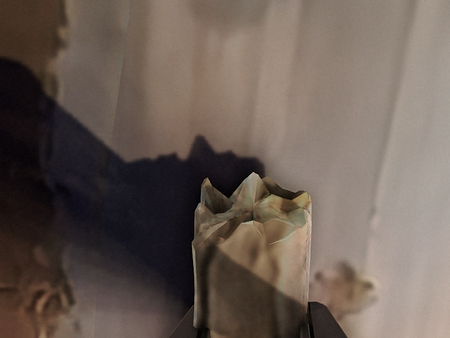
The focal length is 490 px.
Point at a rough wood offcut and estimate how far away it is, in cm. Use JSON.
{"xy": [255, 296], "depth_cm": 8.0}
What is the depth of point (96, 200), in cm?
9.8
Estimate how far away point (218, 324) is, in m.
0.080
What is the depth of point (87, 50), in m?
0.091
